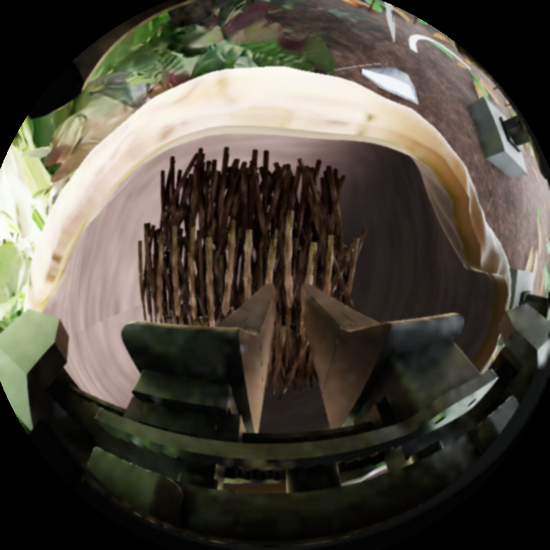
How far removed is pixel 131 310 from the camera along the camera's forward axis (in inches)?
8.48

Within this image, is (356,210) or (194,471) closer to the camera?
(194,471)

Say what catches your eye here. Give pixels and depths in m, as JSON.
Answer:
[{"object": "cutting", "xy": [290, 216], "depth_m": 0.167}]

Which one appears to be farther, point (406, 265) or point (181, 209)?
point (406, 265)

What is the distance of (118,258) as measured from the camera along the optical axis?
20.7cm

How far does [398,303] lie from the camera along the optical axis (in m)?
0.201

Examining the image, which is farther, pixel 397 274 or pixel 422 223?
pixel 397 274

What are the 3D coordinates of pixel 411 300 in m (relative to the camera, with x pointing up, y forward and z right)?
(-0.028, 0.187, 0.150)

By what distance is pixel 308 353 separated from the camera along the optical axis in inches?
7.73

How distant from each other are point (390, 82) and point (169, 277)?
0.425m

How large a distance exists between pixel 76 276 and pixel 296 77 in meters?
0.280

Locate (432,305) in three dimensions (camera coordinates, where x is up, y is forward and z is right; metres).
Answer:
(-0.030, 0.156, 0.155)

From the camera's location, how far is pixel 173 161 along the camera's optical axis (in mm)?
165

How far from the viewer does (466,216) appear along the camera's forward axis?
6.4cm

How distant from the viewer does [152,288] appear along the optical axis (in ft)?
0.589

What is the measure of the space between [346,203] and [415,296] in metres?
0.128

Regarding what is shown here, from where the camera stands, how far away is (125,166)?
0.060 metres

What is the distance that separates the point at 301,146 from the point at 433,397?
0.242 metres
